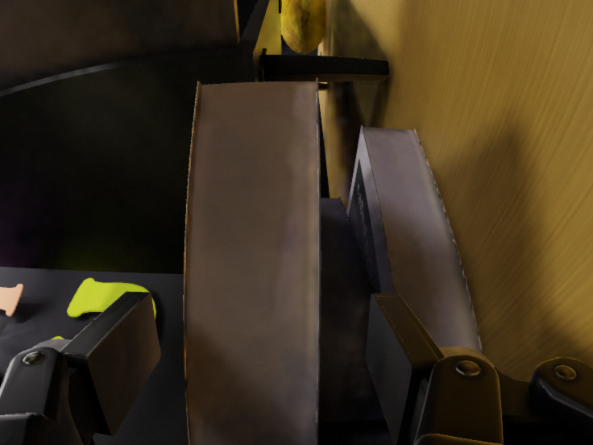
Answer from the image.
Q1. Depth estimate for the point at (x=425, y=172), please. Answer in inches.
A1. 7.7 inches

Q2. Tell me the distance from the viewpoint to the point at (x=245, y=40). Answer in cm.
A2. 28.0 centimeters

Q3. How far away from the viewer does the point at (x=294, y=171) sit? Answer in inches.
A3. 4.2 inches

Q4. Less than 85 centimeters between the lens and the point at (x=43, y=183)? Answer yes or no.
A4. yes

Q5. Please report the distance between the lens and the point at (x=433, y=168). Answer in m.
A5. 0.193 meters

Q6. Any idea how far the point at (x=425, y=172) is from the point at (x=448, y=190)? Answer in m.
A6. 0.026 meters

